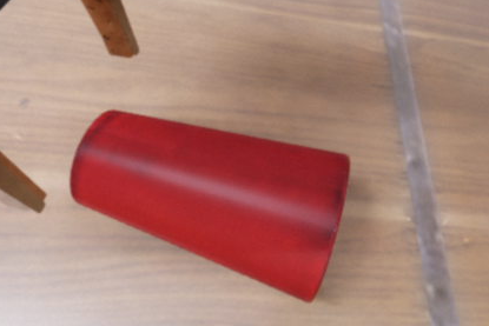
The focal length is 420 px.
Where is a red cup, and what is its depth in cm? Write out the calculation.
Location: (281, 212)
Edge pixels: (78, 145), (338, 232)
Span in the image = √((338 - 78)² + (232 - 145)²) = 274 px
Real span ≈ 13.5 cm
Distance from the camera = focal length · real span / span in the image = 420 · 13.5 / 274 = 20.7 cm
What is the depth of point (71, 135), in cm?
27.5
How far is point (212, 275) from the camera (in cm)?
24.5
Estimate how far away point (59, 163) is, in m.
0.264
